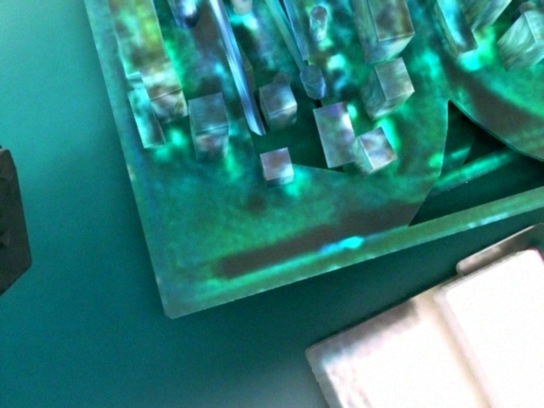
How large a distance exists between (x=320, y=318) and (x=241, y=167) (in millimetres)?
50

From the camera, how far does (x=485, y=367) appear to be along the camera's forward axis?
139 mm

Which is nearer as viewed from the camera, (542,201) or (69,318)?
(542,201)

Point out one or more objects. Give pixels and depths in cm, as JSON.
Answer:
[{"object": "circuit board", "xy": [359, 49], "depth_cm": 15.0}]

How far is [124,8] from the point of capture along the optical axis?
0.457 feet

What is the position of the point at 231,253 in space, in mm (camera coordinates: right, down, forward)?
(-11, 13, 142)

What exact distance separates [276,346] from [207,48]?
0.09 metres

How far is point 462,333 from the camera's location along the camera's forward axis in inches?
5.61

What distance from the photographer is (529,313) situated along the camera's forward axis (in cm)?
14.0

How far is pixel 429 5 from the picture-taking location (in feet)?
0.50

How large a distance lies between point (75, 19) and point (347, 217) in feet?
0.36

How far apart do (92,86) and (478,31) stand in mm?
117

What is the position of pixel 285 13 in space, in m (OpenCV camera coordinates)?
(0.004, -0.062, 0.176)

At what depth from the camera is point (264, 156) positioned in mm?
139

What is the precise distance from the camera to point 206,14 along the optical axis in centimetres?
15.4

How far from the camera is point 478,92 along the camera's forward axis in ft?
0.48

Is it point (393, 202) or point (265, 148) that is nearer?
point (393, 202)
